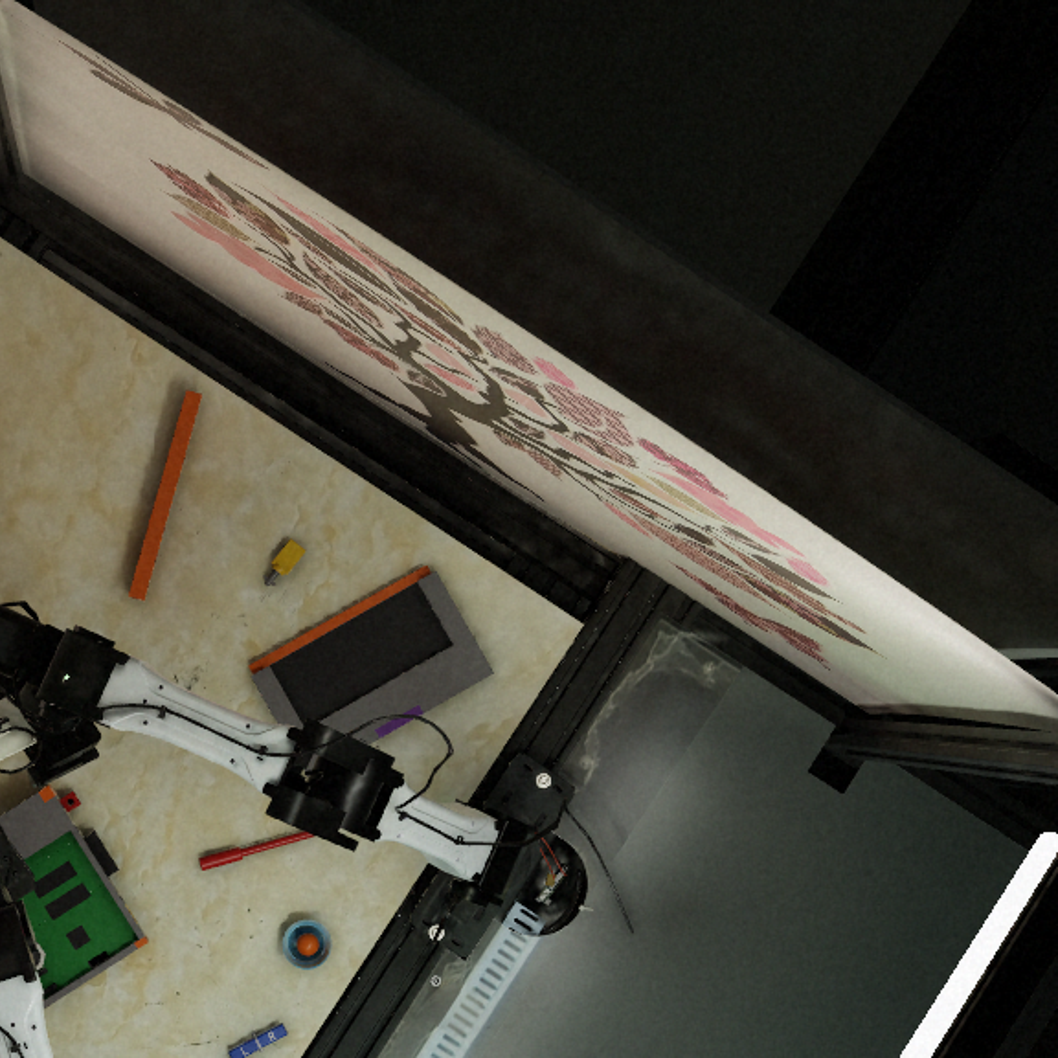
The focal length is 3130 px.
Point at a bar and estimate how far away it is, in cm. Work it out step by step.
Pixel: (157, 515)
Opposite edges: (136, 598), (194, 391)
Size in the image = sqrt((194 - 136)^2 + (598 - 391)^2) = 215 px
Real size ≈ 21.1 cm
Depth = focal length * real size / size in the image = 3130 * 21.1 / 215 = 307.2 cm
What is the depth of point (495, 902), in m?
2.974
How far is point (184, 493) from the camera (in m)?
3.087
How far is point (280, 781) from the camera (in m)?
2.672
